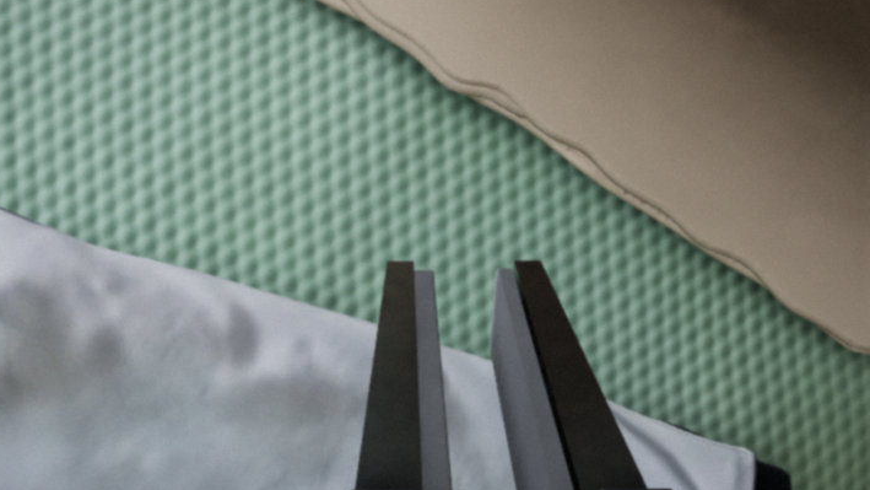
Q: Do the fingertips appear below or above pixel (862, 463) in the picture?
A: Above.
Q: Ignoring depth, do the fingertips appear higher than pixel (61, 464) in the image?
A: Yes.
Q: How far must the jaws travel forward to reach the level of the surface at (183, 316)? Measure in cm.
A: Around 2.5 centimeters.
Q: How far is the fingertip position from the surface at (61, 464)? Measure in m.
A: Around 0.095 meters.
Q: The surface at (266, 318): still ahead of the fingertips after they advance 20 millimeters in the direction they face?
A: Yes.
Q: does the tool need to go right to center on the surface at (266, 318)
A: No.
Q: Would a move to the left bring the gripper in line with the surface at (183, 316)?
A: Yes.
